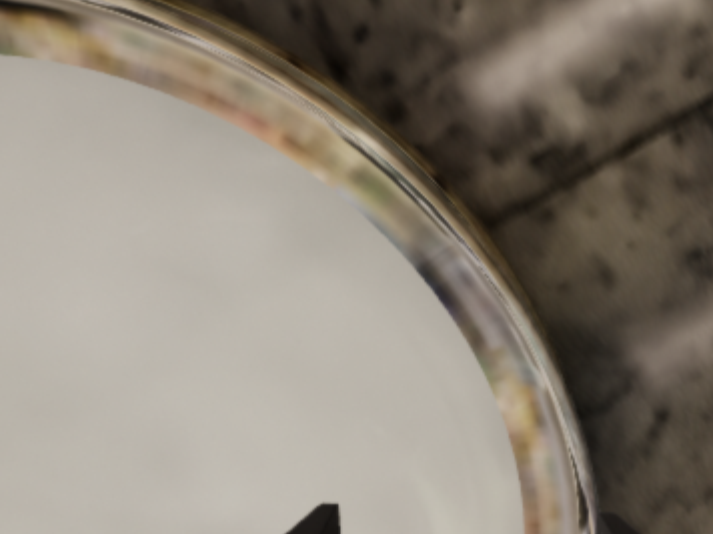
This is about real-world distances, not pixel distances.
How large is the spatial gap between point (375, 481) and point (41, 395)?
10.8 centimetres

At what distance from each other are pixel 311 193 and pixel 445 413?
7.6 centimetres

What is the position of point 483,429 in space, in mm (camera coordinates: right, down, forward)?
(39, 48, 197)

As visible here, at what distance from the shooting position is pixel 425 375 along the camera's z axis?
0.640ft

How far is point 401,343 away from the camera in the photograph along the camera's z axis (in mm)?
193

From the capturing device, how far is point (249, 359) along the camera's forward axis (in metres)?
0.206

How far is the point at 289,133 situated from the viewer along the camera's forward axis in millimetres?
179

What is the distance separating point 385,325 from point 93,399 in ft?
0.318

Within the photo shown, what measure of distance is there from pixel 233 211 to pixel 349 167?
0.116 feet

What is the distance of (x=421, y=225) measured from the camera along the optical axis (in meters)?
0.180

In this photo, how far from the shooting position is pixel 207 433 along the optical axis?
0.218 metres

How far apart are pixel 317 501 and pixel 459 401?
60mm

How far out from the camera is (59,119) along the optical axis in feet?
0.630

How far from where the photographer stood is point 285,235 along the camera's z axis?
0.621 feet

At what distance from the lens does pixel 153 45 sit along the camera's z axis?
17.9 centimetres

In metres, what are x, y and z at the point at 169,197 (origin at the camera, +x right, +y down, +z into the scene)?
(-0.049, -0.019, 0.193)

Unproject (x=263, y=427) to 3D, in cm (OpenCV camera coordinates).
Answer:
(-2.7, 4.9, 21.3)
